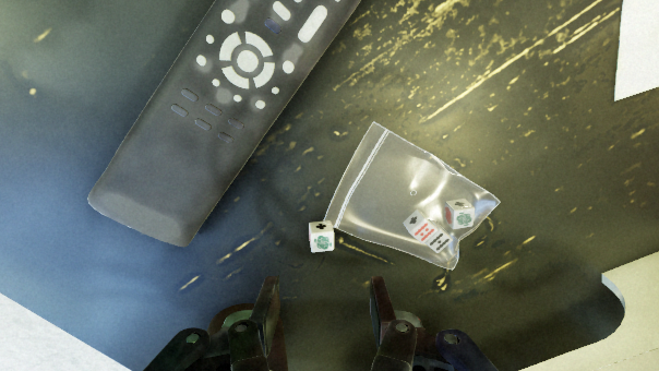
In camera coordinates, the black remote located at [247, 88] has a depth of 18 cm.
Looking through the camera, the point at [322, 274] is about 27 cm away.
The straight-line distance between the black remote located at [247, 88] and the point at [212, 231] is 11 cm.
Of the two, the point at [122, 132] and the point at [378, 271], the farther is the point at [378, 271].
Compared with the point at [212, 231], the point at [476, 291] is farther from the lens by 6 cm.
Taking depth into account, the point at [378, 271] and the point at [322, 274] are 5 cm apart.
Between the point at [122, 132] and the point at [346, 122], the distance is 13 cm.
